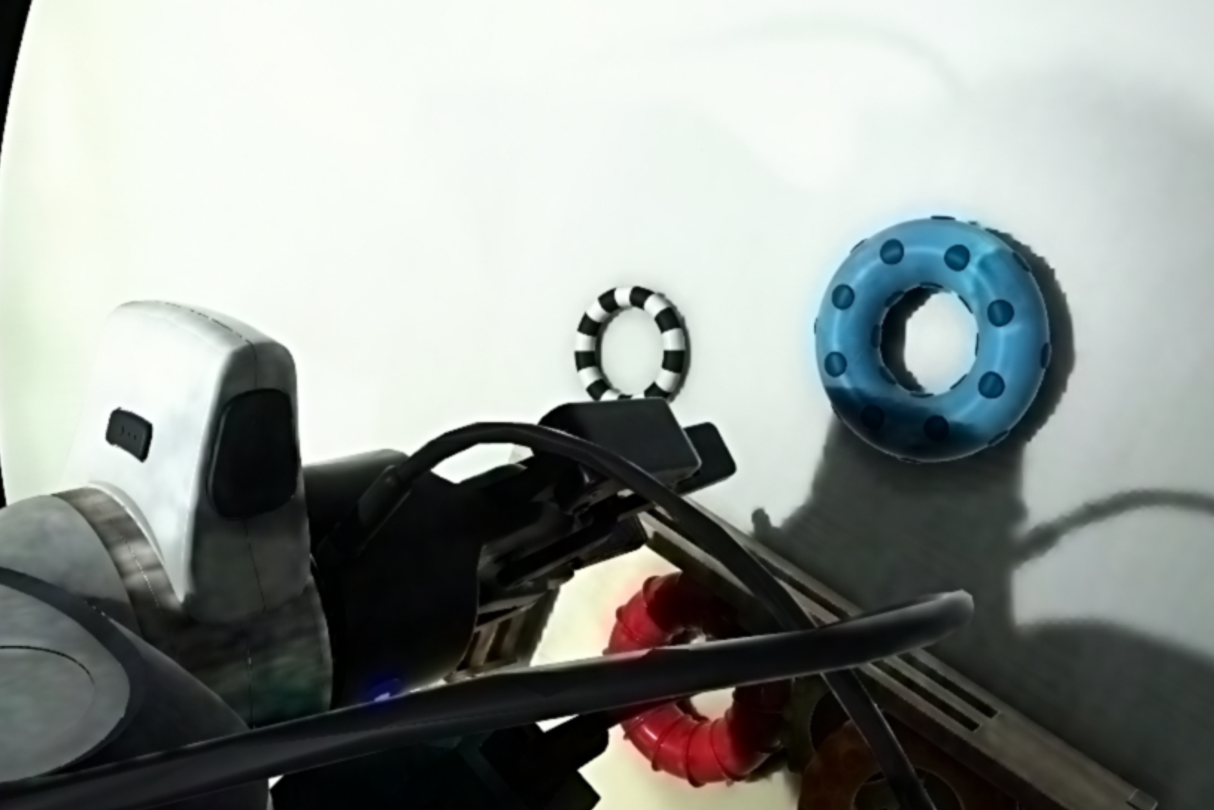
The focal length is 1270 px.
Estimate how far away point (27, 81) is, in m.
0.851
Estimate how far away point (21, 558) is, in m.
0.297
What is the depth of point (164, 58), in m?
0.778
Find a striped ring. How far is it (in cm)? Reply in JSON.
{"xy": [650, 306], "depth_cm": 58.9}
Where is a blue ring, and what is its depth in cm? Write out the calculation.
Pixel: (1002, 309)
Opposite edges: (877, 448), (986, 231)
Size in pixels = sqrt((986 - 877)**2 + (448 - 231)**2) = 243 px
True size ~ 9.6 cm
Depth = focal length * true size / size in pixels = 1270 * 9.6 / 243 = 50.2 cm
